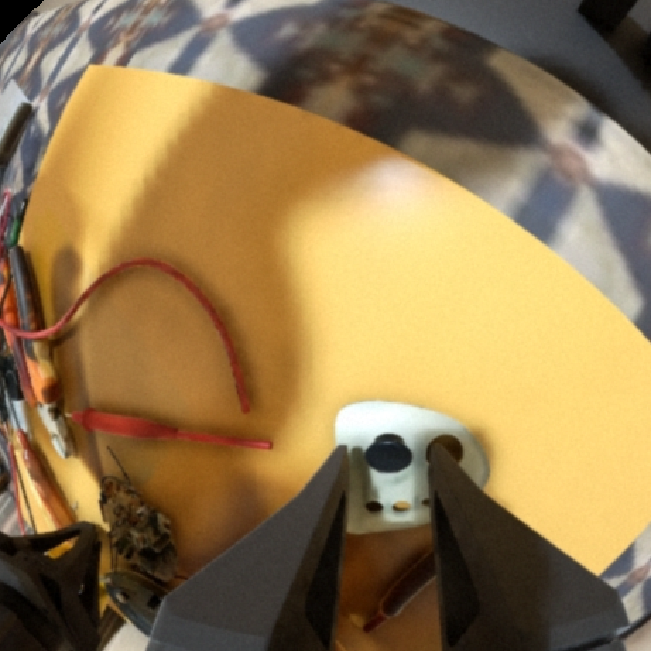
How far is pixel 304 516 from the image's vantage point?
0.061m

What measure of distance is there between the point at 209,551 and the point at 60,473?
155mm

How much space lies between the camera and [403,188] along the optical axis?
114 millimetres

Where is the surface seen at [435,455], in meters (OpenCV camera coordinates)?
(0.031, 0.037, 0.089)

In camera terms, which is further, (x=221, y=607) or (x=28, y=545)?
(x=28, y=545)

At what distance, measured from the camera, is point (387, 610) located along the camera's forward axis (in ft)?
0.409

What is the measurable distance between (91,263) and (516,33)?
17.42 inches

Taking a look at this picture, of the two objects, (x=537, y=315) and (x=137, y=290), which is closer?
(x=537, y=315)

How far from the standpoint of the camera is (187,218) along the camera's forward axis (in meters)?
0.138

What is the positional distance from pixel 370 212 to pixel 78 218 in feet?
0.554

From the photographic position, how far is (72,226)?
161mm

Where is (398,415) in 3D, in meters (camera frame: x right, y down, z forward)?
(0.027, 0.033, 0.119)

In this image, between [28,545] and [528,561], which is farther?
[28,545]

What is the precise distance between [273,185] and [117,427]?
0.458 ft

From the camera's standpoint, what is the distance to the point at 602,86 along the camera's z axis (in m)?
0.217

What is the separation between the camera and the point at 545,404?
108mm

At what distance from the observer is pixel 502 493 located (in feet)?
0.378
